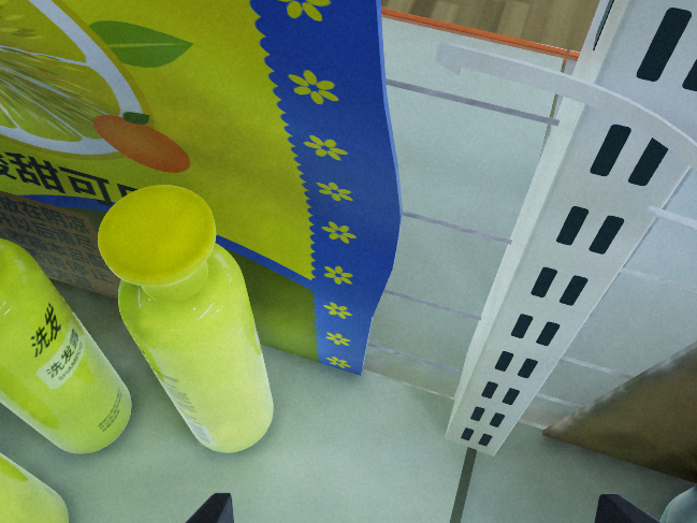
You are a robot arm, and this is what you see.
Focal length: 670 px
- Say which is nearer to the lens: pixel (216, 190) or pixel (98, 503).
= pixel (216, 190)
- Say which is nearer to the lens: pixel (124, 464) or pixel (230, 209).
= pixel (230, 209)
- Say which is nearer to the lens: pixel (5, 426) or pixel (138, 178).
= pixel (138, 178)
- Estimate how far from the lens pixel (46, 514) is. Use m. Leave out the unit.
= 0.329
- Compute the norm of the vector from pixel (46, 514) to pixel (124, 464). Use m. Leave out the unit.
= 0.055
